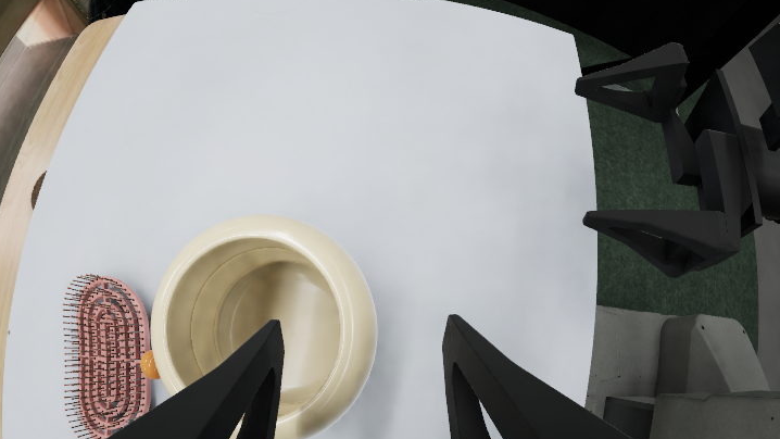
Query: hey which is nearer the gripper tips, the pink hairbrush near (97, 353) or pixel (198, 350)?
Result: Between the pink hairbrush and pixel (198, 350), the closer to the fingers is pixel (198, 350).
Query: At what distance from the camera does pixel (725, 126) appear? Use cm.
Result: Pixel (725, 126) appears at a camera distance of 13.4 centimetres.
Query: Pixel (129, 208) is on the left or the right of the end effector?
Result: From the hand's current position, pixel (129, 208) is to the left.
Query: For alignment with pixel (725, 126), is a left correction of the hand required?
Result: No
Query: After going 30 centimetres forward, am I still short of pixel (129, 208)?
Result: No
